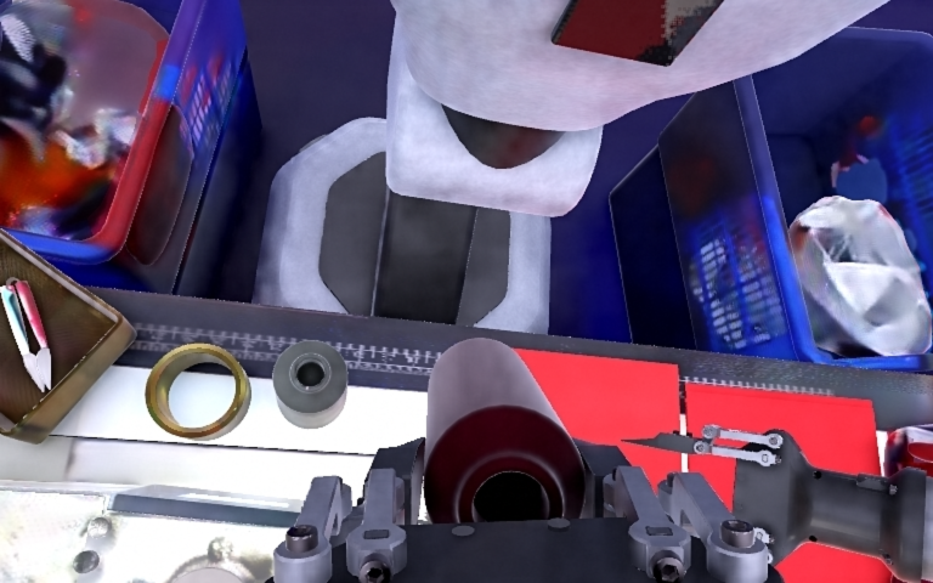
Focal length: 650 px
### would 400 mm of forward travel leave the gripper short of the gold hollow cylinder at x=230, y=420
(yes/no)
No.

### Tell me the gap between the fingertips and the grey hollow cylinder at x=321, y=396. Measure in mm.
About 257 mm.

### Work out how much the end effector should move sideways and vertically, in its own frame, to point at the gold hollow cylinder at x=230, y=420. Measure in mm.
Left by 201 mm / down by 73 mm.

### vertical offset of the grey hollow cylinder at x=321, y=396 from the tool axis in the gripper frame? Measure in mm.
Down by 38 mm.

